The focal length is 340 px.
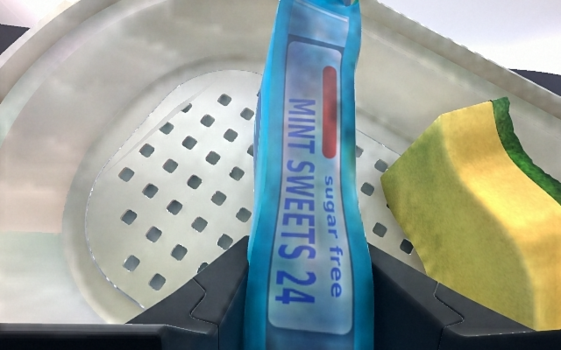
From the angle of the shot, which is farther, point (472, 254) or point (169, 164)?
point (169, 164)

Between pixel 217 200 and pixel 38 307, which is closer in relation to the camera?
pixel 38 307

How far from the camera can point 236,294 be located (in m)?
0.069

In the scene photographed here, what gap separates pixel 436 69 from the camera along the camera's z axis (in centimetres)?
17.0

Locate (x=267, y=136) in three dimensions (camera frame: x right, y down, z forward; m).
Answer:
(-0.003, -0.010, 0.093)

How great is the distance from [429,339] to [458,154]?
0.081m

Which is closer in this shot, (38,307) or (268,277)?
(268,277)

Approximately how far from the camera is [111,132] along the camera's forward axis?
0.625 feet

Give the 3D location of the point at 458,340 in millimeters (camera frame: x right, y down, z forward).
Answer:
(28, 26, 54)

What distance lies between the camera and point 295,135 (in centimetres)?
9.3

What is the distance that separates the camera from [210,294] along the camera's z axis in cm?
6.7

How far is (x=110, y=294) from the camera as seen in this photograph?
16.4 cm

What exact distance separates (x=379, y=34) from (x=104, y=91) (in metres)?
0.147

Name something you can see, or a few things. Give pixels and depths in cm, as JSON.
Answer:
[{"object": "blue package", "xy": [309, 300], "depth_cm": 8.0}]

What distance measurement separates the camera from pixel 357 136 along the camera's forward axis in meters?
0.196

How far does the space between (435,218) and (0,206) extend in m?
0.183

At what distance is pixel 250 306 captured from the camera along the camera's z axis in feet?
0.261

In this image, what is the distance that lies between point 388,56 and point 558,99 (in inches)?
3.07
